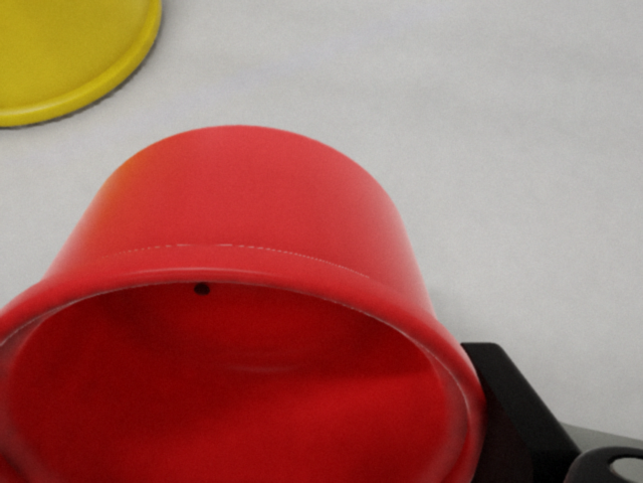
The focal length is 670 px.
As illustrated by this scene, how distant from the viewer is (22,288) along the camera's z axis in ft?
0.558

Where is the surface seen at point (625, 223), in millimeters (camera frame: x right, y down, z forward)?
(83, -5, 182)

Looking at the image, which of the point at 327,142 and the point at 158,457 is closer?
the point at 158,457

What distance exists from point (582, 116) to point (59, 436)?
167mm

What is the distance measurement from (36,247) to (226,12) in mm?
98

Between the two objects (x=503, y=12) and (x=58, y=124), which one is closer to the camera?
(x=58, y=124)

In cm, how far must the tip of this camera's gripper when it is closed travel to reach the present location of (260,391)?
1.8

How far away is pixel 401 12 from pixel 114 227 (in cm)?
16.4

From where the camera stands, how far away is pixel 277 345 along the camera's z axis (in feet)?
0.436

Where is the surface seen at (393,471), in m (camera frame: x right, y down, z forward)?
(0.012, 0.037, 0.107)

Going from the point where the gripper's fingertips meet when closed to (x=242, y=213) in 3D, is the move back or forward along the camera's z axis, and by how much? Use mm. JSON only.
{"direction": "back", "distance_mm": 33}

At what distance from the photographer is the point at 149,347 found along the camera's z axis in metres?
0.127

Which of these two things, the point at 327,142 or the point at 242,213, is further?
the point at 327,142

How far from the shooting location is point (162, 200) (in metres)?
0.084

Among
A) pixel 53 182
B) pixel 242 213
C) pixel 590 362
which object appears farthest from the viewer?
pixel 53 182

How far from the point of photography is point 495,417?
8.2 cm

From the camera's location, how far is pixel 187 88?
0.202 m

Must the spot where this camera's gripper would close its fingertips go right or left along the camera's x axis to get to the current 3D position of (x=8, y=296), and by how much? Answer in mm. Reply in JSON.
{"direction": "left", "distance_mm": 67}

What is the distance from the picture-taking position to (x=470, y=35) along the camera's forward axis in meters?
0.215

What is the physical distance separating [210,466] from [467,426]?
5.2 centimetres

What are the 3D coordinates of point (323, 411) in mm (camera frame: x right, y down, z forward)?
(0, 32, 125)

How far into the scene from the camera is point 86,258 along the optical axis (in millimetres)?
79

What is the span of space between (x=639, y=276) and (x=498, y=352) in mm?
97

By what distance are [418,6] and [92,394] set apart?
166mm

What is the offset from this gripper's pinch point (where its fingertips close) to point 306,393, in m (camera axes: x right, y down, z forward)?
(0.010, 0.005, 0.015)

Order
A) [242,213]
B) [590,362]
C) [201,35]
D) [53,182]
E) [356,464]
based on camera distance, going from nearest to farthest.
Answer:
[242,213]
[356,464]
[590,362]
[53,182]
[201,35]

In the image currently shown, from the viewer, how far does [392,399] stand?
0.372 ft
